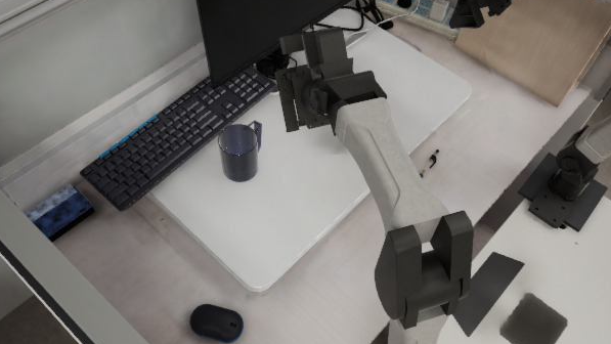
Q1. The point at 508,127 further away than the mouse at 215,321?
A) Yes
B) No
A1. A)

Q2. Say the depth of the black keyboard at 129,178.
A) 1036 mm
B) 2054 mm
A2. A)

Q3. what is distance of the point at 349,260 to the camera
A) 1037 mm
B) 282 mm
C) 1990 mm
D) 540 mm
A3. A)

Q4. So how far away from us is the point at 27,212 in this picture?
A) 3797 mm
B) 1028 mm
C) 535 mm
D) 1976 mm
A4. B)

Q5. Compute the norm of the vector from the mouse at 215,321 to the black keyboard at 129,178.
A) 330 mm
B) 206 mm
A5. A)

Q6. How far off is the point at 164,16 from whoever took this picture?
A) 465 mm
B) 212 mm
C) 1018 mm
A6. C)

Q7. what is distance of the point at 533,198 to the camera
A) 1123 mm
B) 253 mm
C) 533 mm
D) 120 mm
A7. A)

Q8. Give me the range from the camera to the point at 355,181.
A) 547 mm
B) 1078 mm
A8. B)

